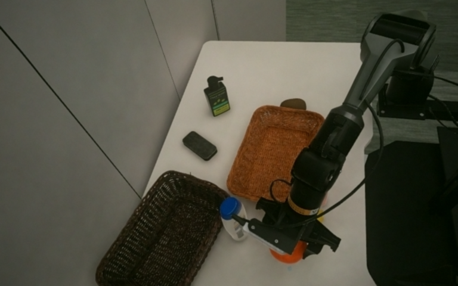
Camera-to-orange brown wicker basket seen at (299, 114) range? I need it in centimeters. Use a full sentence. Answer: The distance from the camera to the orange brown wicker basket seen at (299, 114) is 86.5 cm.
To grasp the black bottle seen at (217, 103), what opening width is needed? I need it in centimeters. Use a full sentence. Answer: The estimated width of the black bottle seen at (217, 103) is 6.6 cm.
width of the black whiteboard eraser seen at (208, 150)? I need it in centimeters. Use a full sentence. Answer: To grasp the black whiteboard eraser seen at (208, 150), the gripper must open about 5.3 cm.
